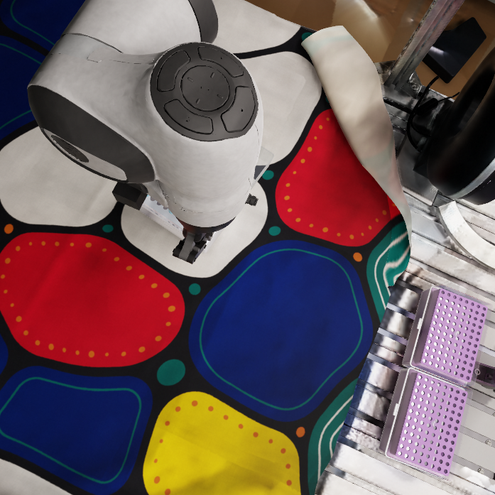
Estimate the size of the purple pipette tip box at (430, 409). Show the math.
Real size: about 11.7 cm
Opposite edges: (414, 467), (439, 377)
Apparent size = sqrt((439 - 414)^2 + (467 - 377)^2) = 93 px
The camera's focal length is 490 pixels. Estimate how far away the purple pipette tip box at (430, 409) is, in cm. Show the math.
Distance from the camera = focal length * real size / apparent size = 490 * 11.7 / 93 = 61.6 cm
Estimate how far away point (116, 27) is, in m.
0.352
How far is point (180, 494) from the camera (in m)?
0.624
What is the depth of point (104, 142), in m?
0.345
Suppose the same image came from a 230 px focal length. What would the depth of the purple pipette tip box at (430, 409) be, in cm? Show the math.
Distance from the camera = focal length * real size / apparent size = 230 * 11.7 / 93 = 28.9 cm
